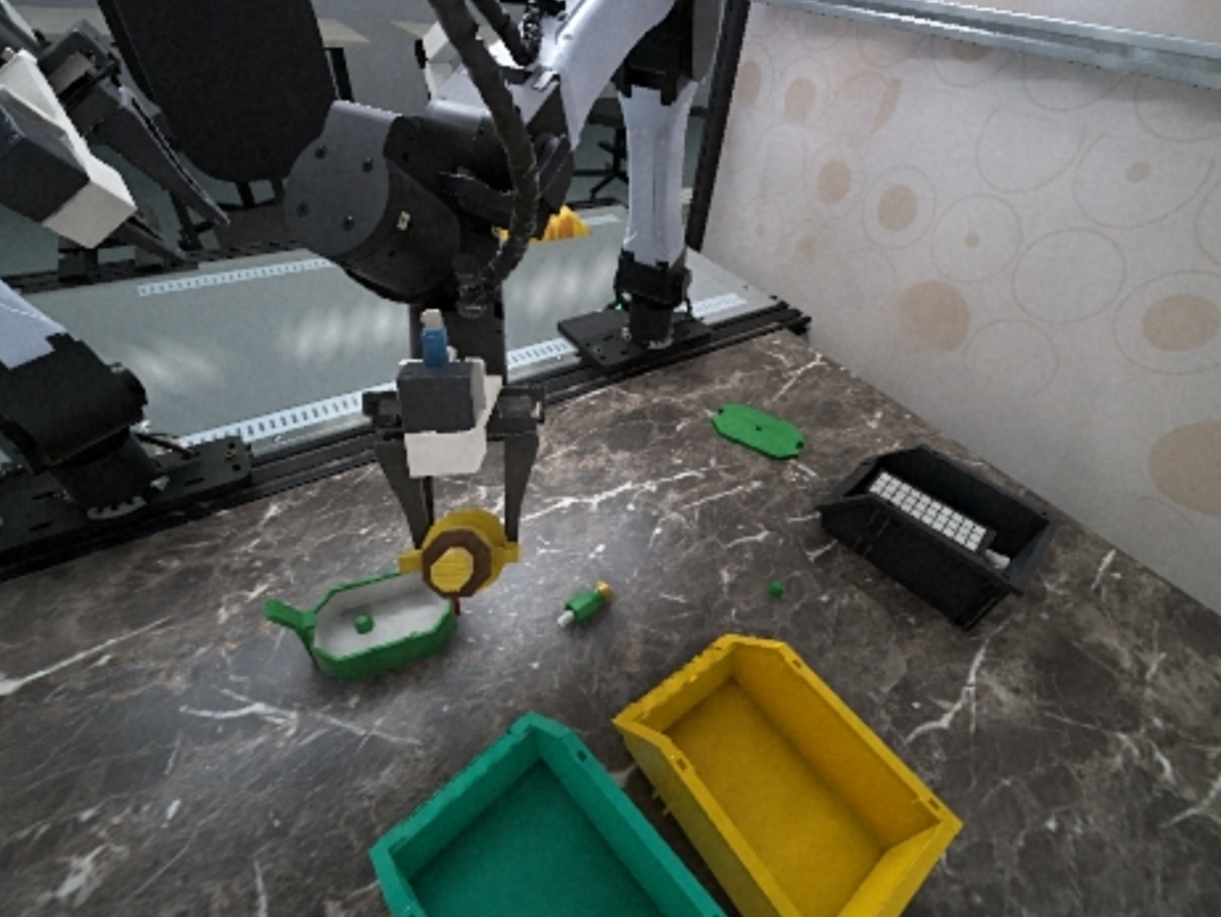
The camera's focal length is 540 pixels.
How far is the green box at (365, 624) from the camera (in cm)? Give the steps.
Real size: about 7.5 cm
Edges: (356, 581), (376, 673)
Size in pixels = sqrt((376 - 356)^2 + (673 - 581)^2) = 94 px
Depth = focal length * real size / size in pixels = 540 * 7.5 / 94 = 43.1 cm
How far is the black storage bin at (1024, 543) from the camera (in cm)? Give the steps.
Real size: about 13.8 cm
Edges: (899, 583), (969, 468)
Size in pixels = sqrt((969 - 899)^2 + (583 - 468)^2) = 135 px
Depth = focal length * real size / size in pixels = 540 * 13.8 / 135 = 55.2 cm
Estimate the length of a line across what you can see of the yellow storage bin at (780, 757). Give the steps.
Real size: about 13.5 cm
Edges: (711, 871), (863, 724)
Size in pixels = sqrt((863 - 711)^2 + (871 - 724)^2) = 211 px
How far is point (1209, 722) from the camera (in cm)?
46.1
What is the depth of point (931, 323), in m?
0.757
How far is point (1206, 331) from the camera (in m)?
0.538
